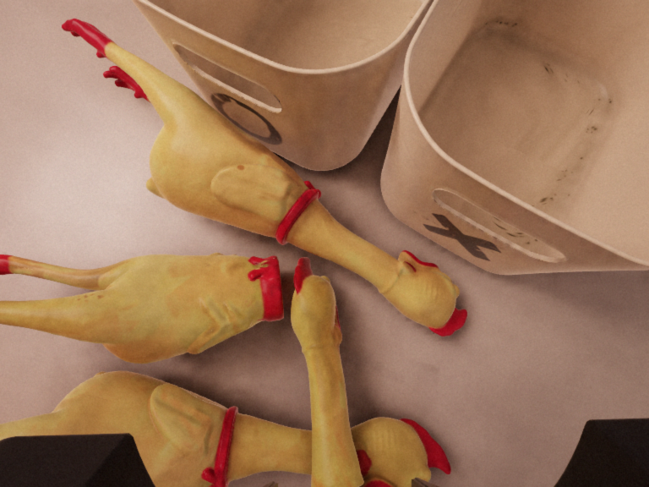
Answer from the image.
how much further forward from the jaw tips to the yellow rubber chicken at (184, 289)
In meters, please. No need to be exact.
0.10 m
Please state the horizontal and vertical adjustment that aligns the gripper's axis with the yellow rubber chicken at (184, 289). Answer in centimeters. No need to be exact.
left: 10 cm; up: 5 cm
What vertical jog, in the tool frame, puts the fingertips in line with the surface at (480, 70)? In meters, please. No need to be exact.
up: 0.22 m
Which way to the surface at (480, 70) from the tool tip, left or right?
right
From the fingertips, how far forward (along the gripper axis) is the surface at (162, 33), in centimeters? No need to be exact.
10 cm
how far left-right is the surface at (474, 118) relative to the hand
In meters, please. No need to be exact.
right: 0.13 m
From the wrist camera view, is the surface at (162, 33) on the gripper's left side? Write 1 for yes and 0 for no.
1
